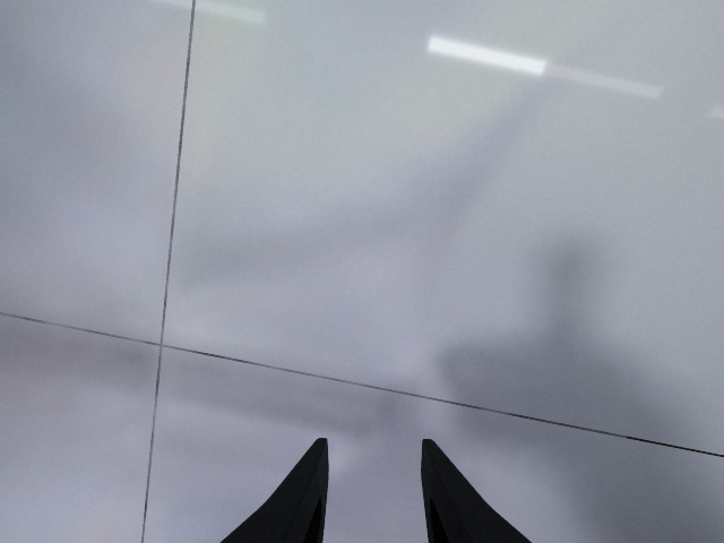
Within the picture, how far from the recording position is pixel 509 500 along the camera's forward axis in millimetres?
234

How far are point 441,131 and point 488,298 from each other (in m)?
0.105

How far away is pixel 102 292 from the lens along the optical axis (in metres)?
0.212

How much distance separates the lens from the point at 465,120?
189 mm

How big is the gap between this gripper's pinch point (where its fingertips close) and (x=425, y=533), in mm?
200

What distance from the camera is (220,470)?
0.234 metres

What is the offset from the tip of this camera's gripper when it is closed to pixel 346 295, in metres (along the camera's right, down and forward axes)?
(-0.014, -0.041, 0.108)

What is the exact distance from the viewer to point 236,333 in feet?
0.705

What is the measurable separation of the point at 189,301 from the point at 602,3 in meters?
0.294

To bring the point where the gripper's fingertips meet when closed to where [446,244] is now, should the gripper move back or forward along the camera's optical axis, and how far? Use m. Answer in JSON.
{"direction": "forward", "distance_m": 0.101}

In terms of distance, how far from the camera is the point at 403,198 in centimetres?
19.7

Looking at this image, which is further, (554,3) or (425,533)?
(425,533)

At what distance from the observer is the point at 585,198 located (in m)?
0.195

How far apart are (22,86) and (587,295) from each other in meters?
0.362

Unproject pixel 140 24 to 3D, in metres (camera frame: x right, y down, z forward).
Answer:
(-0.124, -0.138, 0.183)

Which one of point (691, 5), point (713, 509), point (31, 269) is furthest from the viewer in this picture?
point (713, 509)

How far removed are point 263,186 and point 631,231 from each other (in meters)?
0.225

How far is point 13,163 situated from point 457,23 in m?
0.274

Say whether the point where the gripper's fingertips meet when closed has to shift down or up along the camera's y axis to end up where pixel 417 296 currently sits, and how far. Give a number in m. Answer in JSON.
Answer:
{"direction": "up", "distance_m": 0.040}

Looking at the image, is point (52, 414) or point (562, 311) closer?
point (562, 311)

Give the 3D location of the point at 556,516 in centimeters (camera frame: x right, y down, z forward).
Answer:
(14.0, 17.7, 23.6)

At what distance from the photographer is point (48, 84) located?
189 millimetres

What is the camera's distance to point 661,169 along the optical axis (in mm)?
191

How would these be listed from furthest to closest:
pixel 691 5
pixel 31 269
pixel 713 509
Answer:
pixel 713 509 > pixel 31 269 > pixel 691 5

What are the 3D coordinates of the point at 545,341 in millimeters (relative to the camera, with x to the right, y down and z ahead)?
(119, 45, 212)

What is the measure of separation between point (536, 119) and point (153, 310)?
0.865 feet

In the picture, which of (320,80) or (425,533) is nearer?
(320,80)
